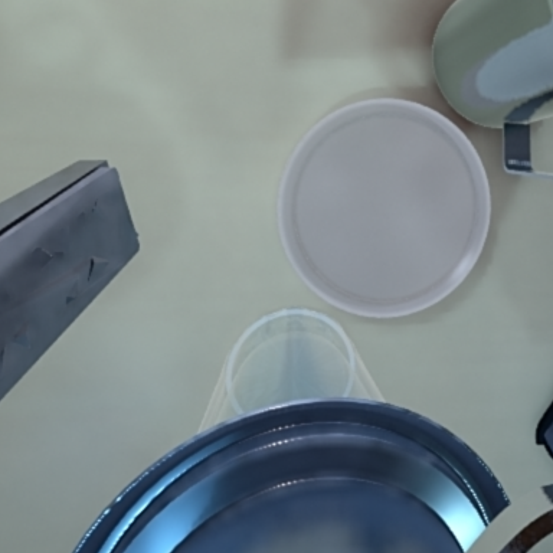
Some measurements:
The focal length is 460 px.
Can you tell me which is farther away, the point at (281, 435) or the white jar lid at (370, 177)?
The white jar lid at (370, 177)
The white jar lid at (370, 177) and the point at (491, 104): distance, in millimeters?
Roughly 60mm
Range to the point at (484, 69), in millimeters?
Roughly 151mm
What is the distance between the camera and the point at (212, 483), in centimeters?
Roughly 9.8cm
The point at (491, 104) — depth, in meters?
Roughly 0.166m
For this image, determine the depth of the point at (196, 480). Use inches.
Roughly 3.9in
